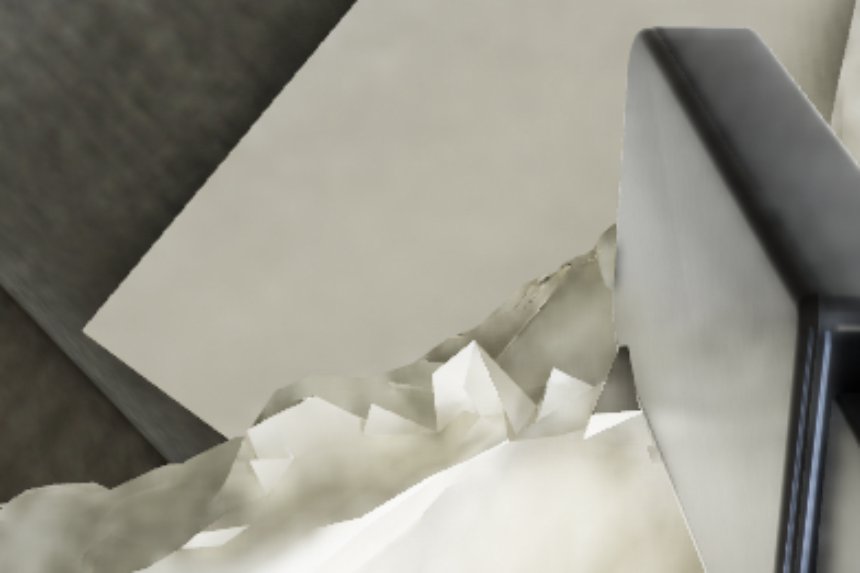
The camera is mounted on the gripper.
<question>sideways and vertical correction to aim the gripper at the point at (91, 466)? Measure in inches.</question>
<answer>left 0.9 / down 4.1</answer>
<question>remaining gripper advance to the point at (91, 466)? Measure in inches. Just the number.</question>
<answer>4.8</answer>
